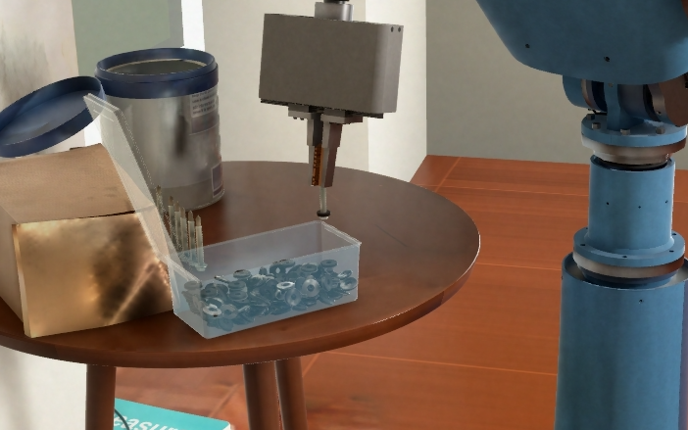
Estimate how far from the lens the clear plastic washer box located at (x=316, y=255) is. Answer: 1.25 meters
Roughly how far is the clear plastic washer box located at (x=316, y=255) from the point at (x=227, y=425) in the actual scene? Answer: 1.52 meters
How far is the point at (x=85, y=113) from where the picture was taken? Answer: 1.46 meters
